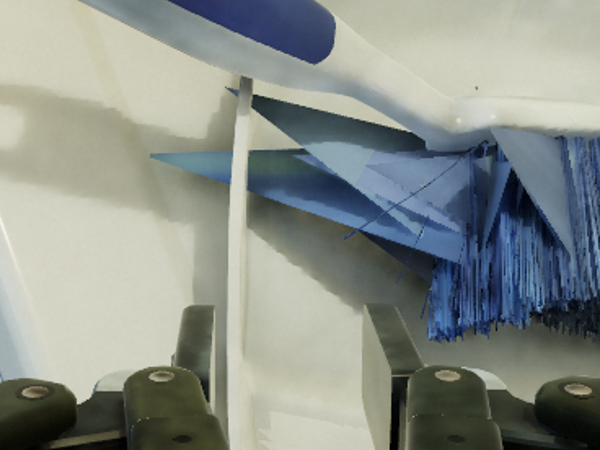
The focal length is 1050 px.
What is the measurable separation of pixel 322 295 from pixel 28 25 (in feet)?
0.375

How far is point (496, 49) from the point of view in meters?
0.363

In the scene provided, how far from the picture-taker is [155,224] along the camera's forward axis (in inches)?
11.53

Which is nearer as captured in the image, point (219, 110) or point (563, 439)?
point (563, 439)

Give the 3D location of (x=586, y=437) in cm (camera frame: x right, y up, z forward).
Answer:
(4.0, -3.0, 14.9)

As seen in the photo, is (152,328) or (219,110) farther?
(219,110)

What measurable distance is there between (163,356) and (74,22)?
0.329 feet

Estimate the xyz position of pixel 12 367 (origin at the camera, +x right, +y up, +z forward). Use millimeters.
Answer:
(-78, -39, 280)

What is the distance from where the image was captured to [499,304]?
0.260m

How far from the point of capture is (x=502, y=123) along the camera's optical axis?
0.914ft

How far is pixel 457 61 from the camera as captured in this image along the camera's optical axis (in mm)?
356

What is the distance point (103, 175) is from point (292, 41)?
0.248ft

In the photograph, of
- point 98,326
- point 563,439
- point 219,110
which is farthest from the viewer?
point 219,110

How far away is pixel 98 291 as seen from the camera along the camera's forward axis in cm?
28.0

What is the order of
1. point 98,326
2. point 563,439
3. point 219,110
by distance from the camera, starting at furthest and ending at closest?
point 219,110, point 98,326, point 563,439

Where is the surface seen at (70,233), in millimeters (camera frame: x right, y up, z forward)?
(-62, -2, 281)

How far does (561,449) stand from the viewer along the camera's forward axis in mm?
153

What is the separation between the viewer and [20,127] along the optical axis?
0.934 ft

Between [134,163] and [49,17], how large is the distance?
0.049 meters

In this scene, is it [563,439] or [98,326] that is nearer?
[563,439]

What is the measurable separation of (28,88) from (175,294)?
0.070 metres

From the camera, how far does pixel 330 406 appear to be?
28.3 centimetres
